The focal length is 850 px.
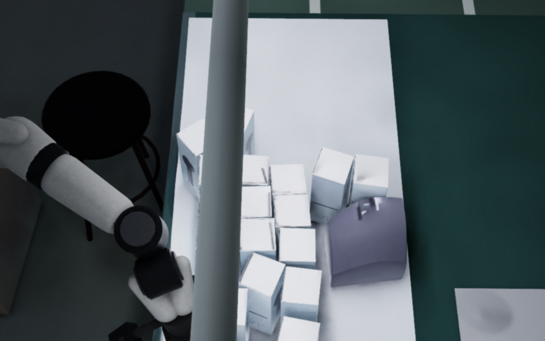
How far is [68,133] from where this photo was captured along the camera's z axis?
7.658ft

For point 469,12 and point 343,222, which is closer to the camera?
point 343,222

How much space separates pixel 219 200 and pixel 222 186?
0.018 meters

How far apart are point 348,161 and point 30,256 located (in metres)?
1.317

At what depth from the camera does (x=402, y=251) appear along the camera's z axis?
1.694 m

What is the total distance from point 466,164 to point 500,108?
0.625 feet

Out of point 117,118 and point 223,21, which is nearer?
point 223,21

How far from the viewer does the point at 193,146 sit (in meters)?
1.741

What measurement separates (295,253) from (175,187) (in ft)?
1.347

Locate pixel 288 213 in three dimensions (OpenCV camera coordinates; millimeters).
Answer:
(32, 83, 1652)

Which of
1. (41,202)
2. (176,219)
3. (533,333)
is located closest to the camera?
(533,333)

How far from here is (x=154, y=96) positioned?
9.806ft

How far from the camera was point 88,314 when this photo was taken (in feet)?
8.293

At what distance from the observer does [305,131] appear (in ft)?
6.512

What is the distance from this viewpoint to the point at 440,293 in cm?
175.6

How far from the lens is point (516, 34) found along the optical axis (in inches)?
84.96

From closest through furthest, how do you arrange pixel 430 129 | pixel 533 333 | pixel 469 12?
pixel 533 333, pixel 430 129, pixel 469 12

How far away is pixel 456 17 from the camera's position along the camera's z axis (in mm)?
2190

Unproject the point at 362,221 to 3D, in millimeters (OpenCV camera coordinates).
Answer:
(179, 102, 1685)

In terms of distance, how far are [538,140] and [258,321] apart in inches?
31.47

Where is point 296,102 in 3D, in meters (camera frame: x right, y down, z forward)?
(0.058, -0.164, 2.034)

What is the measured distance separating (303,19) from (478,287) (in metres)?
0.833
